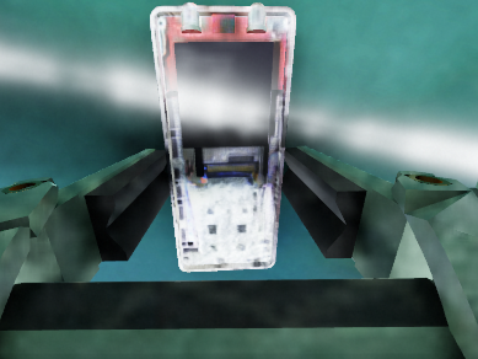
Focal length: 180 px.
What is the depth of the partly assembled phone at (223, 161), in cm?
9.1
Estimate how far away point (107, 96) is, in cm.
10.6
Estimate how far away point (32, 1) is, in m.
0.092
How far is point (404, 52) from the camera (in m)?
0.096
